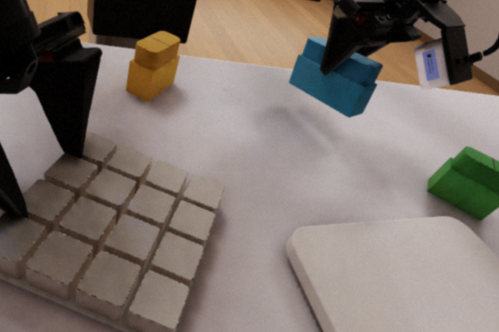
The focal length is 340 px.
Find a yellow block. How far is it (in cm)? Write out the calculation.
Position in the image: (143, 74)
Edge pixels: (144, 100), (161, 30)
Size in the image = sqrt((161 - 144)^2 + (100 - 30)^2) = 72 px
Physical size: about 8.2 cm
Depth = focal length * physical size / size in the image = 340 * 8.2 / 72 = 38.7 cm
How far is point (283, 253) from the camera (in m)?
0.28
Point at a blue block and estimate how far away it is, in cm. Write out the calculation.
Position in the image: (344, 93)
Edge pixels: (297, 56), (372, 94)
Size in the image = sqrt((372 - 297)^2 + (94 - 56)^2) = 84 px
Physical size: about 9.8 cm
Depth = focal length * physical size / size in the image = 340 * 9.8 / 84 = 39.7 cm
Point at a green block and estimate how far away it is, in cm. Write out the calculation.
Position in the image: (477, 184)
Edge pixels: (457, 207), (486, 155)
Size in the image = sqrt((486 - 457)^2 + (207 - 155)^2) = 60 px
Physical size: about 6.4 cm
Depth = focal length * physical size / size in the image = 340 * 6.4 / 60 = 36.3 cm
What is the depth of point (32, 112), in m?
0.32
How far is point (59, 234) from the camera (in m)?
0.21
